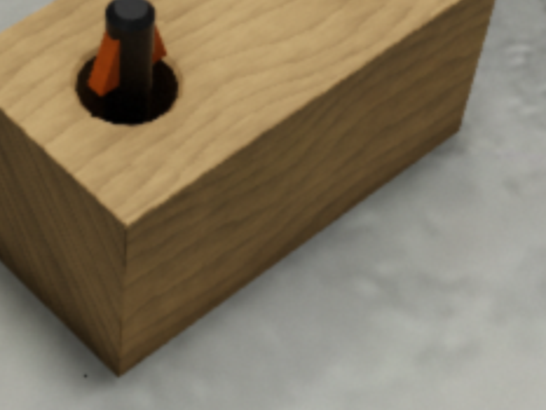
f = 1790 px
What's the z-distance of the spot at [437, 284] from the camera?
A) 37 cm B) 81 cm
A
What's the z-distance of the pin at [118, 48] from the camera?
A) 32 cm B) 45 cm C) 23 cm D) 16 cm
A
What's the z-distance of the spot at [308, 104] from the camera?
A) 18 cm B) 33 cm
B
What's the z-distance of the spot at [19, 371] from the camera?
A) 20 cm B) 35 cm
B
